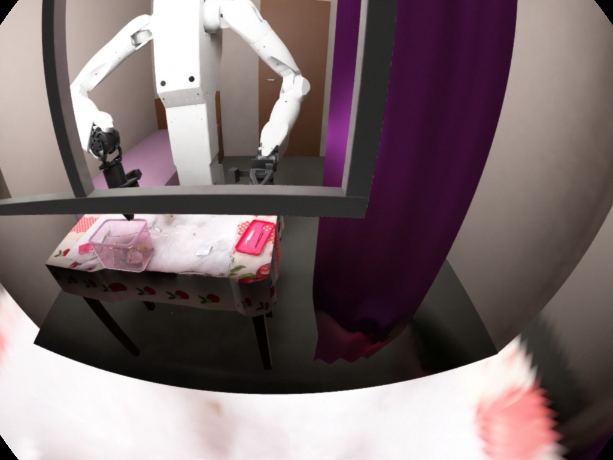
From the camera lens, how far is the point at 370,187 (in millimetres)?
341

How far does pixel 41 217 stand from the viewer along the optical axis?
1.066 metres

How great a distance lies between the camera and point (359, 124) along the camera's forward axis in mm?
286

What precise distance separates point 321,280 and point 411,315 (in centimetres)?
36.4

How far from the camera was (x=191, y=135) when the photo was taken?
937 mm

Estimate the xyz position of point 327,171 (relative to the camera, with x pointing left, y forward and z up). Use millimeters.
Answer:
(-38, 449, 105)

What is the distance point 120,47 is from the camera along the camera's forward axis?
60.6 centimetres

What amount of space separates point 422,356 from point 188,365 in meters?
1.221

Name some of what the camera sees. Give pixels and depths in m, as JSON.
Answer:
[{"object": "translucent pink plastic box", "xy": [127, 254], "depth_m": 0.545}]

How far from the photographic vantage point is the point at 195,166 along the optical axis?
1.024 meters

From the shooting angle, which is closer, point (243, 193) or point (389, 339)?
point (243, 193)

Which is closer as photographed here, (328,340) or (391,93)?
(391,93)

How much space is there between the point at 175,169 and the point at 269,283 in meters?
1.518

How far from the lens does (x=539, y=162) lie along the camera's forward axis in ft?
2.867

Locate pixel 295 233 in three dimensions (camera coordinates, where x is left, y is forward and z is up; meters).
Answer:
(0.085, 1.951, -0.030)

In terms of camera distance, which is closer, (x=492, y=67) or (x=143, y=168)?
(x=492, y=67)

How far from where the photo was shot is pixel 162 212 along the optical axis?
1.156ft

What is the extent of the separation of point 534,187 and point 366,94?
1.299 m
